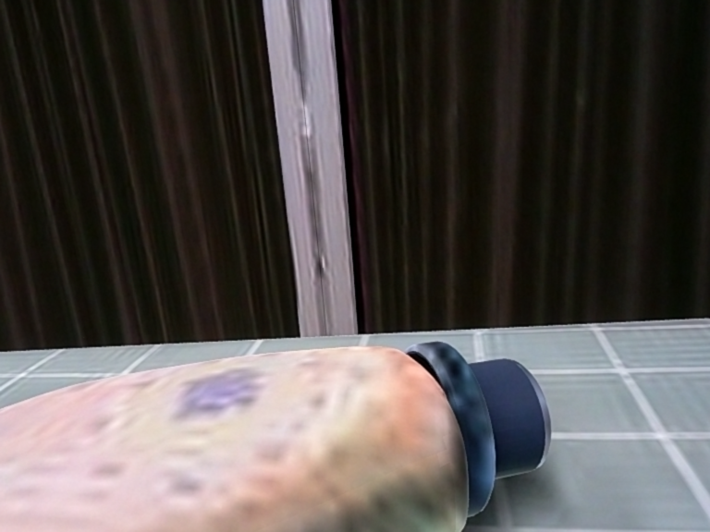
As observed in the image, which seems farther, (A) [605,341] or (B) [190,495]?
(A) [605,341]

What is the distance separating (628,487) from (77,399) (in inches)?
5.22

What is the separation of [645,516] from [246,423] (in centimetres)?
9.6

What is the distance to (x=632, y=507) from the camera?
0.435ft

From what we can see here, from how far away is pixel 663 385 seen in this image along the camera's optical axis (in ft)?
0.607

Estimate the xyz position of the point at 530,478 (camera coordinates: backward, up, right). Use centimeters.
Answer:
(-14.6, -5.6, 4.6)

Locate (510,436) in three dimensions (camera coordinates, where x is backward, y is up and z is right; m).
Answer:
(-0.124, -0.038, 0.035)

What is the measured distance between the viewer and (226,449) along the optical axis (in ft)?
0.325

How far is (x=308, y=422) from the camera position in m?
0.105

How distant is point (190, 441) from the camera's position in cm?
10.1

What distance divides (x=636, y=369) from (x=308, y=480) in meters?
0.148

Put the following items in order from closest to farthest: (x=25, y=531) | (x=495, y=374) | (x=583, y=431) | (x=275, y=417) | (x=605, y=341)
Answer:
1. (x=25, y=531)
2. (x=275, y=417)
3. (x=495, y=374)
4. (x=583, y=431)
5. (x=605, y=341)

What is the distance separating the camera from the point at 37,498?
0.296 feet

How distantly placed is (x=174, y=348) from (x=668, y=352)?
0.672 ft

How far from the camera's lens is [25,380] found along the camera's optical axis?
0.768 feet

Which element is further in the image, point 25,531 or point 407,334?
point 407,334

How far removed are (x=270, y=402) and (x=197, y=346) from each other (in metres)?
0.153

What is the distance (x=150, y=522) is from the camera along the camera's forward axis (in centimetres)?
8.7

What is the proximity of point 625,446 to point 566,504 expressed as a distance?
0.105 feet

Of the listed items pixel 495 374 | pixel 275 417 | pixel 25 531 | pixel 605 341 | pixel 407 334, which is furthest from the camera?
pixel 407 334

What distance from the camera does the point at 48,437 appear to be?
4.15 inches

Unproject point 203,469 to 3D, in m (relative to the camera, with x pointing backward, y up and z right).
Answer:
(-0.095, -0.035, -0.026)

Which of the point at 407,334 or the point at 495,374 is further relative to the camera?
the point at 407,334
